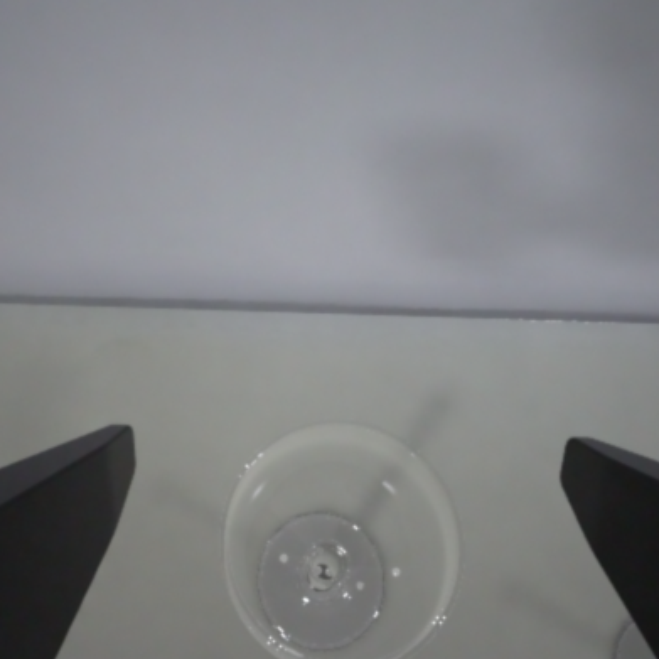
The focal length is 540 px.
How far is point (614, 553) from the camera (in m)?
0.09
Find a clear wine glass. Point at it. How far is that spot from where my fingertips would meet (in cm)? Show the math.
Where the fingertips would meet: pixel (347, 457), depth ≈ 11.0 cm
Clear wine glass: pixel (321, 526), depth ≈ 17.8 cm
Forward = object depth − fingertip depth = 17.8 − 11.0 = 6.8 cm
Right of the fingertips ≈ -0.1 cm
Down from the fingertips ≈ 3.6 cm
Distance = √(forward² + right² + down²) = √(6.8² + (-0.1)² + 3.6²) = 7.7 cm
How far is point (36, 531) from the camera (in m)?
0.07
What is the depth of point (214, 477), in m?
0.26
